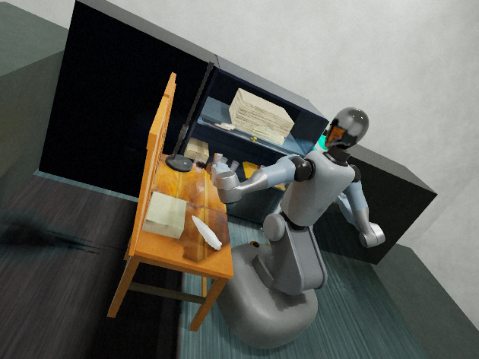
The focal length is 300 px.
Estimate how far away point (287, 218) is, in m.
1.578
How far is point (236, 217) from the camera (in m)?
2.328
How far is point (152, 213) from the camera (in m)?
1.292
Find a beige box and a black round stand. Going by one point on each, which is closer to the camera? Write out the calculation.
Beige box: at (163, 212), depth ≈ 133.2 cm
Black round stand: at (175, 159), depth ≈ 184.1 cm
Comparison: 133.2 < 184.1
Closer to the camera: beige box
